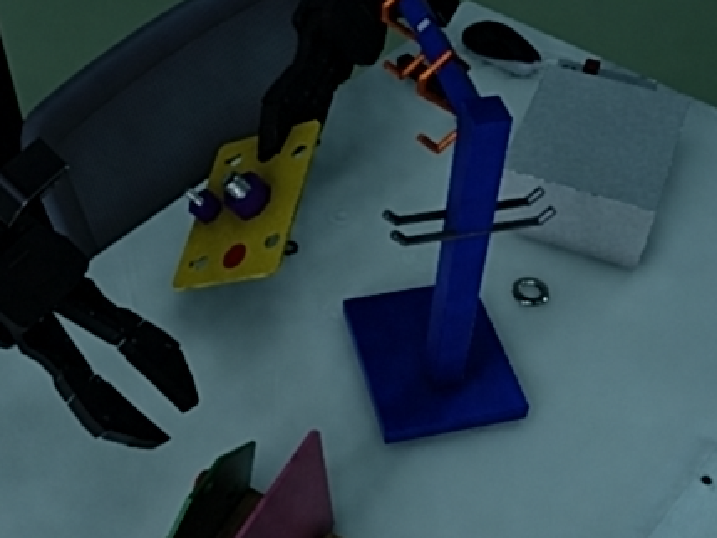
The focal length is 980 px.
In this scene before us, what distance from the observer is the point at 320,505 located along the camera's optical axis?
748 mm

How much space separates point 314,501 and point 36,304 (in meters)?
0.252

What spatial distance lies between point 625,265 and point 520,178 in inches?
5.58

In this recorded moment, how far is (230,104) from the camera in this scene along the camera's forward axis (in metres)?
1.118

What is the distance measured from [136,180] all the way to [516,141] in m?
0.401

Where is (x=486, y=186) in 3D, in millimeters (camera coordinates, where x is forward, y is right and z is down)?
(697, 90, -59)

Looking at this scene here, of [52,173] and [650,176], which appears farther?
[650,176]

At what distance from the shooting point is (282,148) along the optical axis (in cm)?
92.1

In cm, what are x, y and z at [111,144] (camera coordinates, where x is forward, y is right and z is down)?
(98.7, -25.4, -12.7)

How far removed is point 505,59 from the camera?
4.012ft

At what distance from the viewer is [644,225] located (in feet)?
3.161

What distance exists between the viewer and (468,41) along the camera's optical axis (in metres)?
1.251

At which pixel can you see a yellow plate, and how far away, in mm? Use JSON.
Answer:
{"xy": [283, 171], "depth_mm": 900}

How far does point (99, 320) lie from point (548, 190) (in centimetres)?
46.9

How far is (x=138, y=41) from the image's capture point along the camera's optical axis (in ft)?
3.254

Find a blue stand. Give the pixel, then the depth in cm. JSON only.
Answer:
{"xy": [444, 366], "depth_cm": 84.6}

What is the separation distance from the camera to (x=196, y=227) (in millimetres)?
933

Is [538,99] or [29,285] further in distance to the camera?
[538,99]
